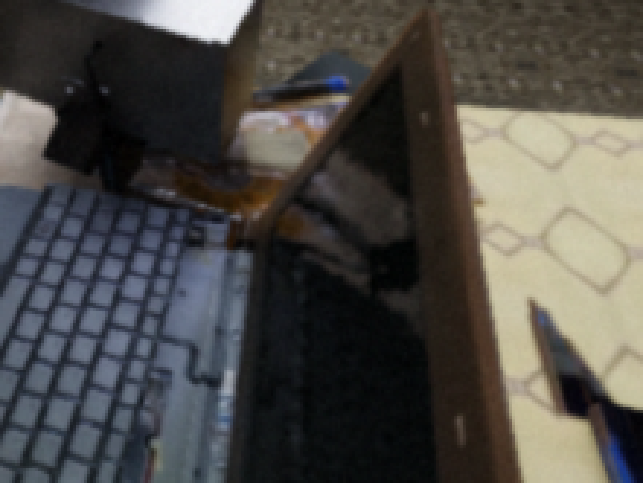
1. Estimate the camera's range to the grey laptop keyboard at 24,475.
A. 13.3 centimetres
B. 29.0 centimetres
B
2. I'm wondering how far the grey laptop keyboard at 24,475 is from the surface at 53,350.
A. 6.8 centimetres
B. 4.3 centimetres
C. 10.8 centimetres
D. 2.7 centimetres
A
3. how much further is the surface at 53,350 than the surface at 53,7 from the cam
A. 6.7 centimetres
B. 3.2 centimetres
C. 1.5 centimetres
A
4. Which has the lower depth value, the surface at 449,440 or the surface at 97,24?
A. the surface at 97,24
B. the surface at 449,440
B
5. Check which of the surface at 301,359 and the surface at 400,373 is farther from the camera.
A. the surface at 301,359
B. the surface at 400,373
A
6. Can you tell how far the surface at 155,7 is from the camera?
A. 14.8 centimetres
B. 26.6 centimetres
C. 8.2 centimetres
B
